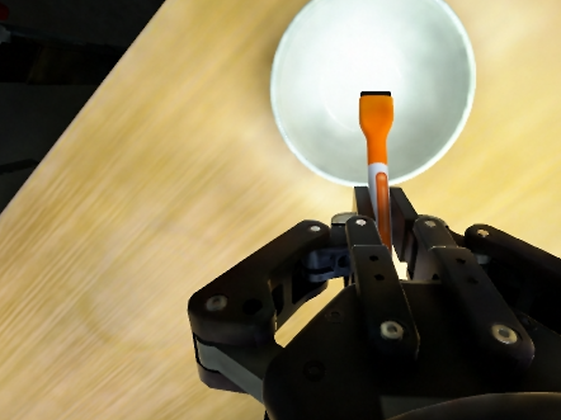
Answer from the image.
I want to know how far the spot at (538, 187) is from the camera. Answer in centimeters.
25.7 centimeters
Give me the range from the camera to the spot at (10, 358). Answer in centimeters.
42.6 centimeters
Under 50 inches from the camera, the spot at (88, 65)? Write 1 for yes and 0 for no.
1
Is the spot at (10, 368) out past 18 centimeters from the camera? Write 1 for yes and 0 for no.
1
